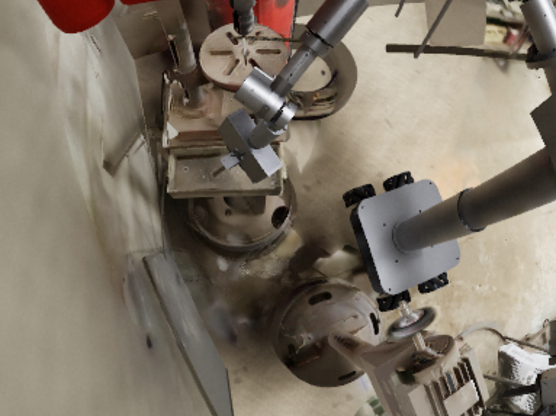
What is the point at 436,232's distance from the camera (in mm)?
1173

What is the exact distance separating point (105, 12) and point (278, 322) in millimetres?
1549

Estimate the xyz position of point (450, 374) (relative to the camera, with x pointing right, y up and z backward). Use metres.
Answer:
(0.335, -0.317, -0.514)

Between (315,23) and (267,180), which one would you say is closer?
(315,23)

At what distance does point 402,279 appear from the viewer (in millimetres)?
1497

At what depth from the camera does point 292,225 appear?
70.89 inches

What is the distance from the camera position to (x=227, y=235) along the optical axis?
5.140 feet

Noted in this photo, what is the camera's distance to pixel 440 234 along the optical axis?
1.15m

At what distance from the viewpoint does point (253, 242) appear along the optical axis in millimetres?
1559

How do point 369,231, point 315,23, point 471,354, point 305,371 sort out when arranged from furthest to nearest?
1. point 369,231
2. point 305,371
3. point 471,354
4. point 315,23

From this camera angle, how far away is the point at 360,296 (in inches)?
59.66

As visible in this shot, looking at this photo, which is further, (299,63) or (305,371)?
(305,371)

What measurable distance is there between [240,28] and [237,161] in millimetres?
286

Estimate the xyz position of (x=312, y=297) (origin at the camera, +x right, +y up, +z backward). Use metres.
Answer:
(0.169, -0.424, -1.509)

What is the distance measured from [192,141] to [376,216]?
1034mm

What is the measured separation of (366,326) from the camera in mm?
1433

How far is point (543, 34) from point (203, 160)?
92.4 centimetres
